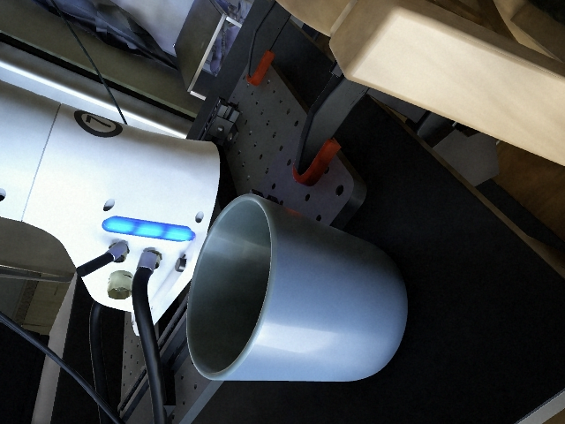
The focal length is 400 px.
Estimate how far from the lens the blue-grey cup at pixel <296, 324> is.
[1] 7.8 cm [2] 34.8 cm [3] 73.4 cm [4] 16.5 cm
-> [4] 16.5 cm
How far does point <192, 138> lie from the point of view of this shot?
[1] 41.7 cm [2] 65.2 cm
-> [2] 65.2 cm
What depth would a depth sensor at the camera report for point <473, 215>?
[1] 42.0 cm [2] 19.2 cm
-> [2] 19.2 cm
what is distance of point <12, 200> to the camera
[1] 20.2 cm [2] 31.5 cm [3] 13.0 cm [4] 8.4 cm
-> [2] 31.5 cm
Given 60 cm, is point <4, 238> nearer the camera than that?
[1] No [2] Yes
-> [1] No
